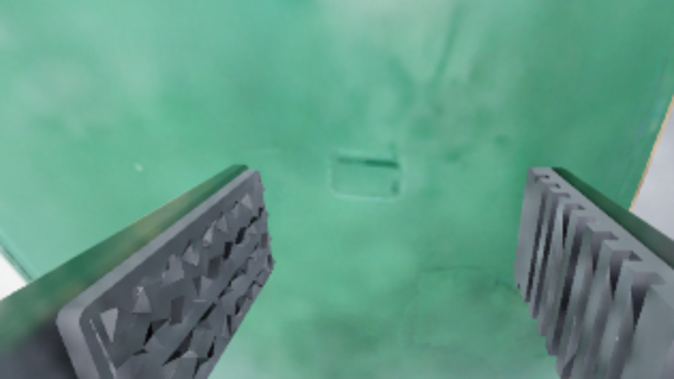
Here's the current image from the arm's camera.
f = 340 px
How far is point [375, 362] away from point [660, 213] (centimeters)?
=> 125.9 centimetres
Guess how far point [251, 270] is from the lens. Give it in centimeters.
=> 6.6 centimetres
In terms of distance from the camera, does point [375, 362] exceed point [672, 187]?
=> no
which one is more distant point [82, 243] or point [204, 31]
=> point [82, 243]
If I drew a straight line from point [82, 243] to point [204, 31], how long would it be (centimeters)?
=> 13.0 centimetres
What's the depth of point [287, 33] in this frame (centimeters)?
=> 12.0 centimetres
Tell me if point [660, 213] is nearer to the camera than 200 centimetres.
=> yes
